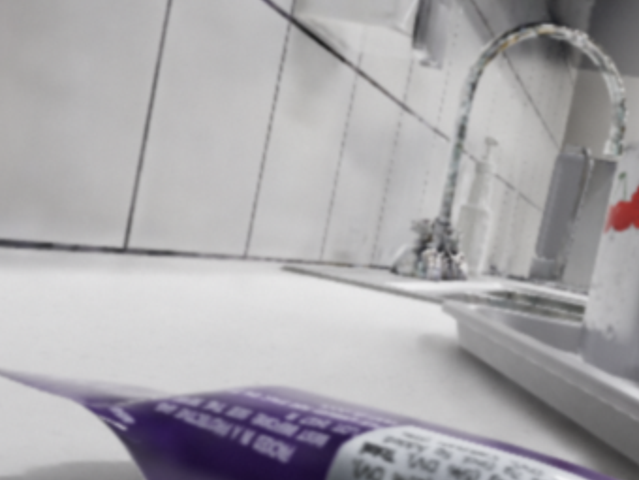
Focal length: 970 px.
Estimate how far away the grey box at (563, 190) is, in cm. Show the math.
True size ≈ 24.9 cm
Edge pixels: (547, 259), (572, 152)
Size in pixels = √((572 − 547)² + (259 − 152)²) = 110 px
Depth = focal length × true size ÷ size in pixels = 970 × 24.9 ÷ 110 = 219.6 cm
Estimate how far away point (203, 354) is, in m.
0.293
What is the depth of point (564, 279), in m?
2.216
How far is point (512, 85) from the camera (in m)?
1.923
